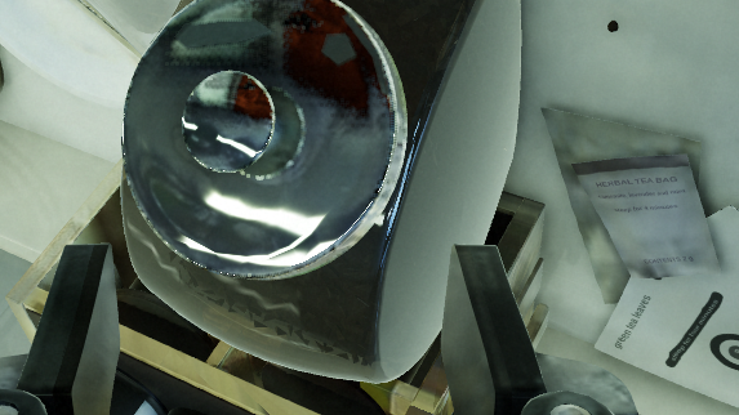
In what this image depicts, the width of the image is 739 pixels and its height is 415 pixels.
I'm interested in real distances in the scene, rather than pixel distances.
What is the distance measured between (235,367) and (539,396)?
0.477 m

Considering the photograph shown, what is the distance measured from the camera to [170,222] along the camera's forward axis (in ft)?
1.467

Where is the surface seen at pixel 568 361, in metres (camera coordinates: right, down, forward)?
(0.027, 0.021, 0.144)

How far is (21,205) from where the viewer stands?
2.650 feet

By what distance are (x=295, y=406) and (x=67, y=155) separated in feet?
1.293

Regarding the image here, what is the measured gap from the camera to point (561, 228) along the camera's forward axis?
2.099ft

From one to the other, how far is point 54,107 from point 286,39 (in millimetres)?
440

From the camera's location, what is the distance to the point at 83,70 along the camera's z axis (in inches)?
28.92

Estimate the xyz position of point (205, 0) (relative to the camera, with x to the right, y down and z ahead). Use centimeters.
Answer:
(-7.1, -9.0, 44.8)

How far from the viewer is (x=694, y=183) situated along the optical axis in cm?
55.2

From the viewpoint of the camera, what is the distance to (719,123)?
0.530 metres

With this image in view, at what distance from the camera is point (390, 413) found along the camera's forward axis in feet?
1.867

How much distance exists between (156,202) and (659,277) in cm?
31.2

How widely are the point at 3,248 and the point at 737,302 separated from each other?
0.538 m

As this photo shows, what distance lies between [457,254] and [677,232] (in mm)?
442

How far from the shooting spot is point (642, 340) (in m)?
0.666

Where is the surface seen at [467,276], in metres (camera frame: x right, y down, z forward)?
(0.014, 0.010, 0.154)

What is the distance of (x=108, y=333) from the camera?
0.155m
